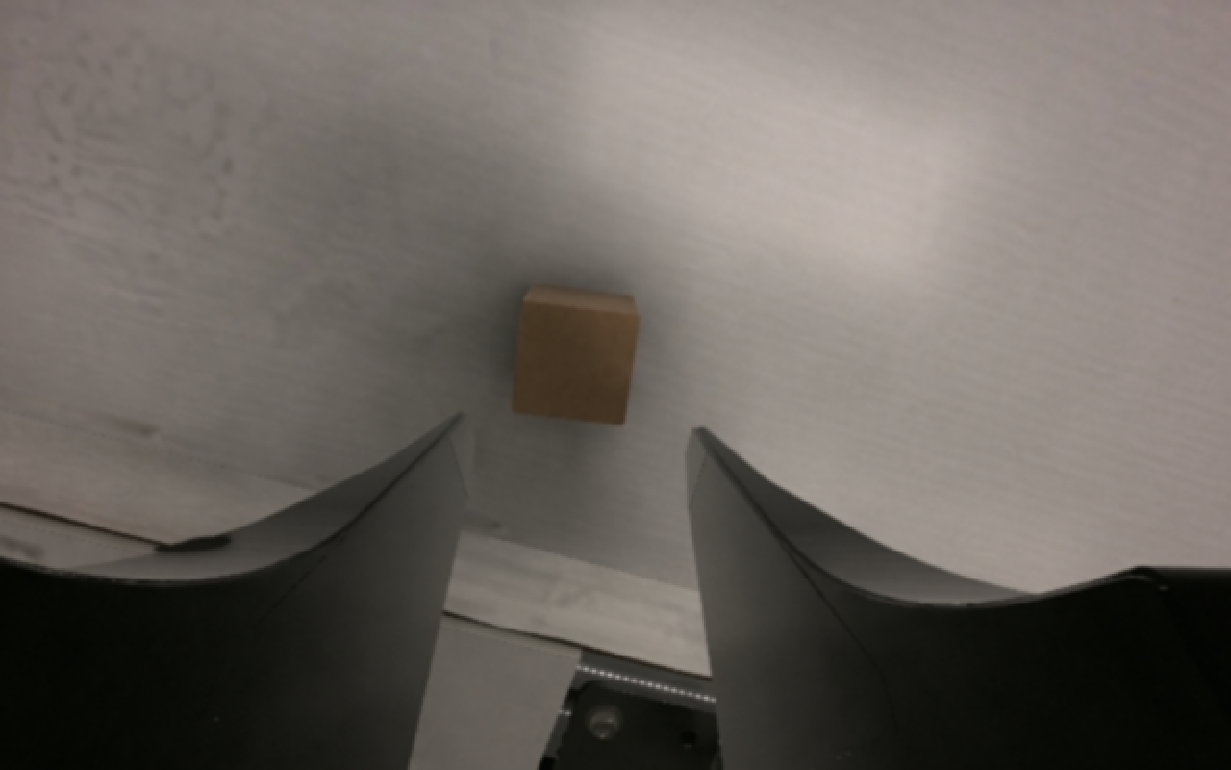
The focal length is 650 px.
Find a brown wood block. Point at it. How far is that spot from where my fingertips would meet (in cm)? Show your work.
Where the fingertips would meet: pixel (576, 408), depth: about 13.9 cm
Brown wood block: pixel (591, 360), depth: about 15.9 cm
Forward = object depth - fingertip depth = 15.9 - 13.9 = 2.0 cm
Right of the fingertips: about 0.3 cm
Down from the fingertips: about -1.1 cm
Distance = sqrt(forward^2 + right^2 + down^2) = sqrt(2.0^2 + 0.3^2 + (-1.1)^2) = 2.3 cm
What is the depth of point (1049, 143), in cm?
17.4
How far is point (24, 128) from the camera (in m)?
0.168
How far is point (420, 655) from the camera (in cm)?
11.2
